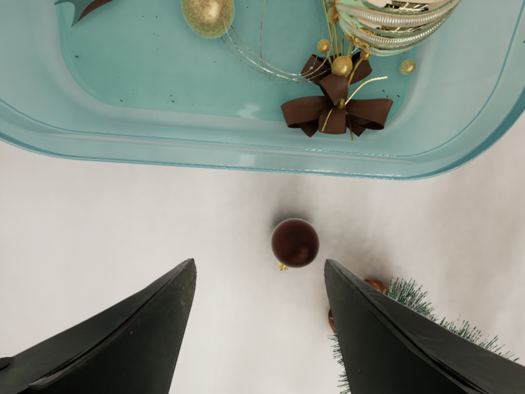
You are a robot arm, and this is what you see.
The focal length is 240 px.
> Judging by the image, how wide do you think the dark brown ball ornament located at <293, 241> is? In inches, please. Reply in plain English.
Probably around 1.8 in.
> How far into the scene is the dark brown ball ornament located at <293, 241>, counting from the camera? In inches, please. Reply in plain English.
Around 8.5 in.
